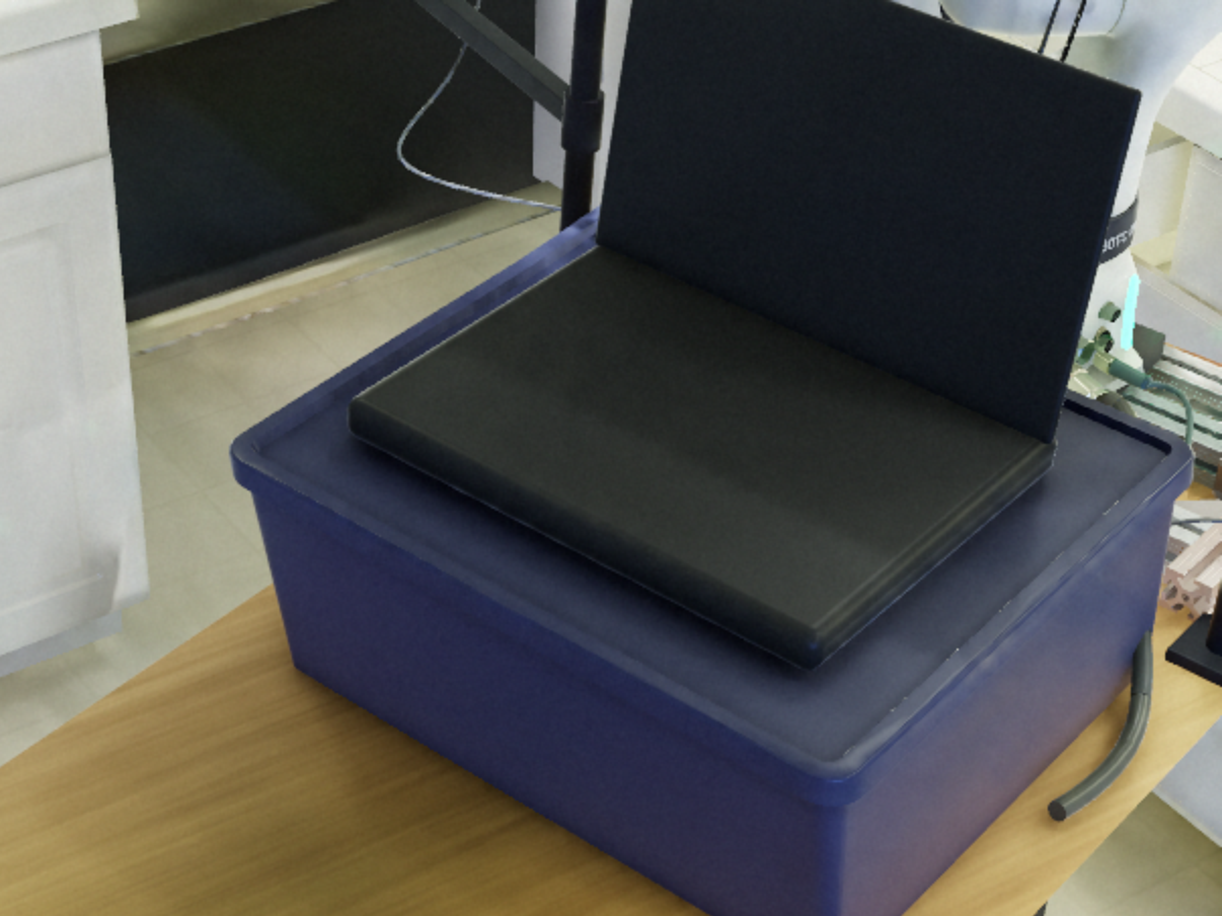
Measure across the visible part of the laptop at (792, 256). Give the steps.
True size ≈ 41.5 cm
Endpoints: (626, 577), (921, 10)
Size in the image = √((921 - 626)² + (577 - 10)²) = 639 px
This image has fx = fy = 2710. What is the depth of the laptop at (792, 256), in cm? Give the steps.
Distance from the camera = focal length × true size / size in the image = 2710 × 41.5 / 639 = 176.0 cm
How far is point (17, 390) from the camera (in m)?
2.98
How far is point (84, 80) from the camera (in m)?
2.83
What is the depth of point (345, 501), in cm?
177.2
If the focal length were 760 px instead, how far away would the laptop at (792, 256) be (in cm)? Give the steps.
Distance from the camera = focal length × true size / size in the image = 760 × 41.5 / 639 = 49.4 cm
